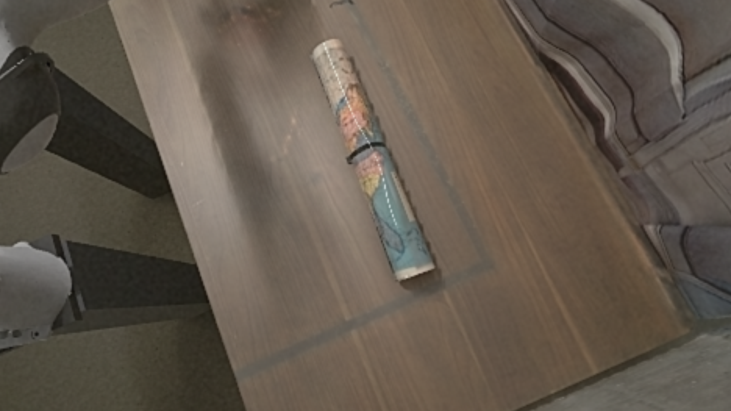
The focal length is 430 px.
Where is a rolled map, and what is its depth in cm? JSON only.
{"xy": [411, 244], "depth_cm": 70.9}
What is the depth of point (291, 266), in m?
0.78
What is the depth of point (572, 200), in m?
0.77
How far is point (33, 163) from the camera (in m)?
1.82
